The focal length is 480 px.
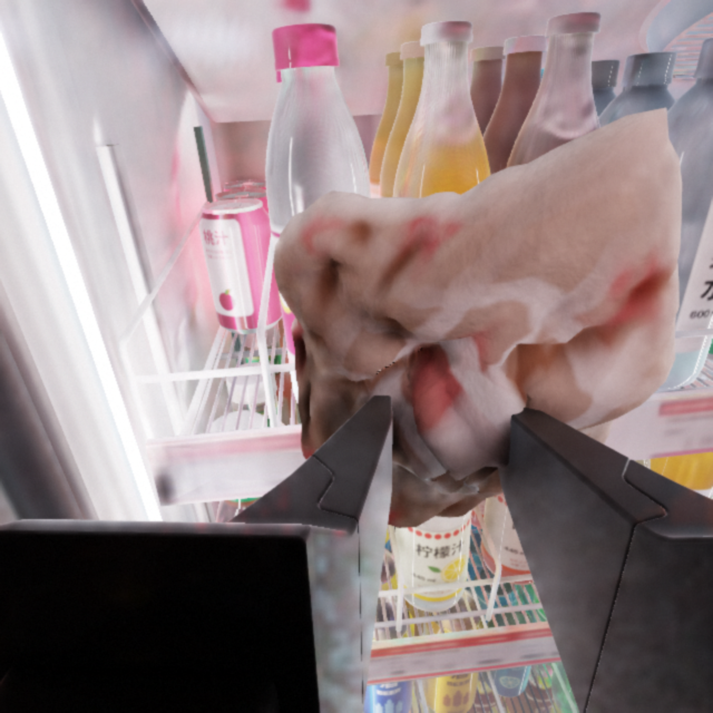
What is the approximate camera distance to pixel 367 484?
0.217 ft

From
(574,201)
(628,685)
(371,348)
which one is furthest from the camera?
(371,348)

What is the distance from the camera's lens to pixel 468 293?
8.9cm

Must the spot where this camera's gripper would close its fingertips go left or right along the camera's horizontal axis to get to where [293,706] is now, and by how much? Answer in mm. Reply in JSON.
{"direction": "left", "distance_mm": 23}

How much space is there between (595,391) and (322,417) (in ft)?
0.199

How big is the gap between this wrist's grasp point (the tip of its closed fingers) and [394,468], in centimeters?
1.8

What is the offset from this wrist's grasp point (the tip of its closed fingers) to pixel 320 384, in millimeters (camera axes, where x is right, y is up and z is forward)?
(-26, 7, 10)

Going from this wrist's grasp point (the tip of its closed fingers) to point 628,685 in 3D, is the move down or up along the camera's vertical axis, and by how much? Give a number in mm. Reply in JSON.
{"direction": "down", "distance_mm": 27}

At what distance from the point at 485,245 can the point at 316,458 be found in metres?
0.049

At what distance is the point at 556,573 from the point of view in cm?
7.6

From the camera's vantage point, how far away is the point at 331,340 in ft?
0.343

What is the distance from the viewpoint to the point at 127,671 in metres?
0.041

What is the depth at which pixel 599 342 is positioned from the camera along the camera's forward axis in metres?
0.093

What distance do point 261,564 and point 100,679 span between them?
0.019 meters

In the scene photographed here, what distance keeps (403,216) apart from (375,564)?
6.9cm

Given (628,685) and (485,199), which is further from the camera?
(485,199)

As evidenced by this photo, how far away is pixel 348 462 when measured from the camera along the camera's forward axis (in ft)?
0.238

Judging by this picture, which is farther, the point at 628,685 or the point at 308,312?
the point at 308,312

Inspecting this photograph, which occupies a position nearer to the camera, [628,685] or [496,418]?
[628,685]

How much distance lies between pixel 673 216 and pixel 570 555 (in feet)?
0.201

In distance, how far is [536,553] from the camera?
84mm

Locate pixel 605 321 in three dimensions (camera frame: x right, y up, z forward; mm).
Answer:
(47, 7, 91)

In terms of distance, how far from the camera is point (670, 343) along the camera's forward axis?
0.316ft

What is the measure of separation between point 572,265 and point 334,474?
56mm

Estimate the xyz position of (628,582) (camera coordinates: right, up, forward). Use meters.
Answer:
(0.033, -0.027, 0.058)

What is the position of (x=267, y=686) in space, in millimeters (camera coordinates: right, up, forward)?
(-7, -28, 40)

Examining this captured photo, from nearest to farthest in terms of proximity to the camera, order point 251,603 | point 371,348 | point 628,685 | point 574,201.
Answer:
point 251,603 < point 628,685 < point 574,201 < point 371,348
